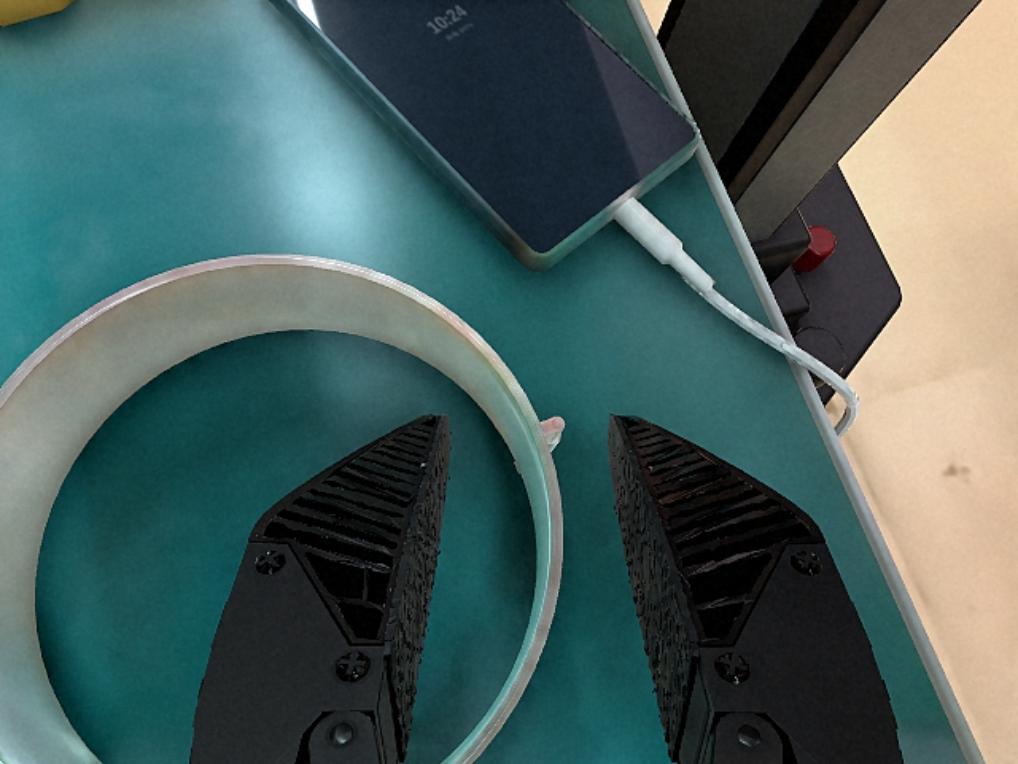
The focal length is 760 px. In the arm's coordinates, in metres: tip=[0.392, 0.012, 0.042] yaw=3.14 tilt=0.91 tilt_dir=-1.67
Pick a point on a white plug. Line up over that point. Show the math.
White plug: at (649, 225)
Where the gripper would land: (520, 442)
Error right in the picture ≈ 0.041 m
Error up in the picture ≈ 0.072 m
Picture right, in the arm's axes = (cos(yaw), sin(yaw)) = (cos(3.14), sin(3.14)) = (-1.000, 0.002)
Picture up, in the arm's axes = (-sin(yaw), cos(yaw)) = (-0.002, -1.000)
Move = error right × picture right + error up × picture up = 0.041 × (-1.000, 0.002) + 0.072 × (-0.002, -1.000) = (-0.041, -0.072) m
Target = tip + move = (0.392, 0.012) + (-0.041, -0.072) = (0.351, -0.060) m
Length of the move = √((-0.041)² + (-0.072)²) = 0.083 m
Lined up before the move (within 0.02 m)? 0.083 ≥ 0.02, so no
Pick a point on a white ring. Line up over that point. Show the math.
White ring: at (304, 288)
Where the gripper would land: (520, 442)
Error right in the picture ≈ -0.052 m
Error up in the picture ≈ 0.034 m
Picture right, in the arm's axes = (cos(yaw), sin(yaw)) = (cos(3.14), sin(3.14)) = (-1.000, 0.002)
Picture up, in the arm's axes = (-sin(yaw), cos(yaw)) = (-0.002, -1.000)
Move = error right × picture right + error up × picture up = -0.052 × (-1.000, 0.002) + 0.034 × (-0.002, -1.000) = (0.052, -0.034) m
Target = tip + move = (0.392, 0.012) + (0.052, -0.034) = (0.444, -0.022) m
Length of the move = √(0.052² + (-0.034)²) = 0.062 m
Lined up before the move (within 0.02 m)? 0.062 ≥ 0.02, so no
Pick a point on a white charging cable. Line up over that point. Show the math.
White charging cable: at (726, 306)
Where the gripper would land: (520, 442)
Error right in the picture ≈ 0.065 m
Error up in the picture ≈ 0.049 m
Picture right, in the arm's axes = (cos(yaw), sin(yaw)) = (cos(3.14), sin(3.14)) = (-1.000, 0.002)
Picture up, in the arm's axes = (-sin(yaw), cos(yaw)) = (-0.002, -1.000)
Move = error right × picture right + error up × picture up = 0.065 × (-1.000, 0.002) + 0.049 × (-0.002, -1.000) = (-0.065, -0.049) m
Target = tip + move = (0.392, 0.012) + (-0.065, -0.049) = (0.327, -0.037) m
Length of the move = √((-0.065)² + (-0.049)²) = 0.081 m
Lined up before the move (within 0.02 m)? 0.081 ≥ 0.02, so no
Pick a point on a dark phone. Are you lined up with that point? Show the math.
Dark phone: at (579, 150)
Where the gripper would land: (520, 442)
Error right in the picture ≈ 0.021 m
Error up in the picture ≈ 0.096 m
Picture right, in the arm's axes = (cos(yaw), sin(yaw)) = (cos(3.14), sin(3.14)) = (-1.000, 0.002)
Picture up, in the arm's axes = (-sin(yaw), cos(yaw)) = (-0.002, -1.000)
Move = error right × picture right + error up × picture up = 0.021 × (-1.000, 0.002) + 0.096 × (-0.002, -1.000) = (-0.021, -0.096) m
Target = tip + move = (0.392, 0.012) + (-0.021, -0.096) = (0.371, -0.084) m
Length of the move = √((-0.021)² + (-0.096)²) = 0.098 m
Lined up (within 0.02 m)? 0.098 ≥ 0.02, so no
